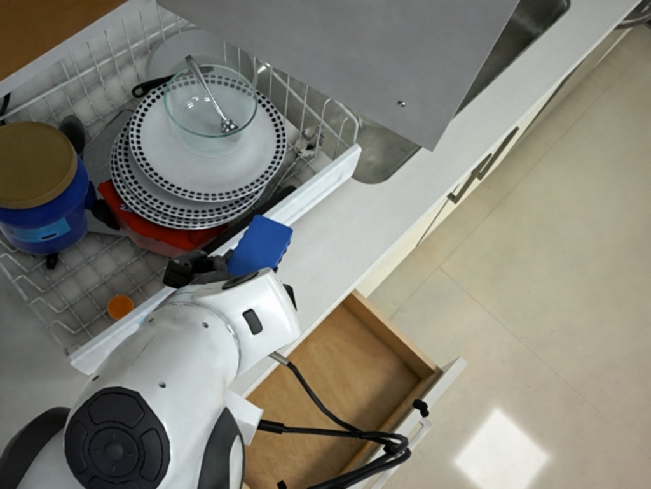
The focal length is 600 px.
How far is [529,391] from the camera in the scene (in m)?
1.920

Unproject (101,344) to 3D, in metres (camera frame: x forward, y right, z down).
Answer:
(0.854, -0.317, 0.141)

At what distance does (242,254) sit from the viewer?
0.693m

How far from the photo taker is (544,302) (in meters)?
2.038

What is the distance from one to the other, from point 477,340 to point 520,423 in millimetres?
285

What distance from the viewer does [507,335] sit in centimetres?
198.0

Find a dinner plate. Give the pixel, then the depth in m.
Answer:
[125, 200], 0.979 m

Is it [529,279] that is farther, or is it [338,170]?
[529,279]

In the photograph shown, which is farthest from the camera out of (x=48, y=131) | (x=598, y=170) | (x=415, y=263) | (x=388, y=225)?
(x=598, y=170)

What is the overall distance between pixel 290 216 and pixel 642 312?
157.5 cm

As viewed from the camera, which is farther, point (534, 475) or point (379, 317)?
point (534, 475)

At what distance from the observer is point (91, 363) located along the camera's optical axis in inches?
34.91

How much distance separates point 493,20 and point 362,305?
2.443 ft

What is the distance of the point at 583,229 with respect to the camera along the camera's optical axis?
2160 millimetres

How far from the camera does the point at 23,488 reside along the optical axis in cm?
42.5

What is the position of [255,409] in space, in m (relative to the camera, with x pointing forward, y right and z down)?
(0.560, -0.065, 0.153)

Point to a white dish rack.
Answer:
[234, 58]

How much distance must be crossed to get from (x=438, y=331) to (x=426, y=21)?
156.4 cm

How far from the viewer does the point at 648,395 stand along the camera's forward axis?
1962 millimetres

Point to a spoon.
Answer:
(232, 125)
